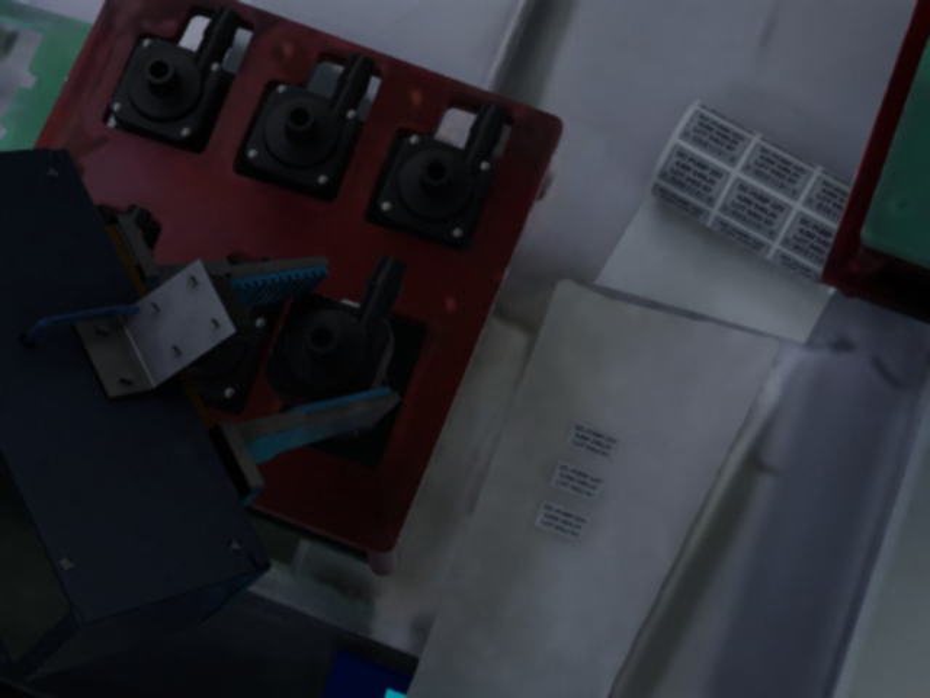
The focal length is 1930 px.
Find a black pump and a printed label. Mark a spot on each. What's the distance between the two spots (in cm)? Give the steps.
Black pump: pixel (454, 195), depth ≈ 78.5 cm
Printed label: pixel (573, 477), depth ≈ 88.6 cm
Difference across the image ≈ 13.3 cm
Depth difference = 88.6 - 78.5 = 10.1 cm
Distance = sqrt(difference across the image^2 + depth difference^2) = sqrt(13.3^2 + 10.1^2) = 16.7 cm
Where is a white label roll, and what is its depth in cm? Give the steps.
Location: (740, 236)
Edges: (701, 313), (786, 148)
Span in the image = sqrt((786 - 701)^2 + (313 - 148)^2) = 186 px
Real span ≈ 8.7 cm
Depth = focal length * real span / span in the image = 1930 * 8.7 / 186 = 90.3 cm
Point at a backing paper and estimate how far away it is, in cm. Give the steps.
Location: (593, 354)
Edges: (485, 479), (679, 551)
Span in the image = sqrt((679 - 485)^2 + (551 - 479)^2) = 207 px
Real span ≈ 9.4 cm
Depth = focal length * real span / span in the image = 1930 * 9.4 / 207 = 87.6 cm
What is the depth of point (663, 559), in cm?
88.0
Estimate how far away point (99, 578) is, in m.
0.563
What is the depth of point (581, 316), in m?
0.911
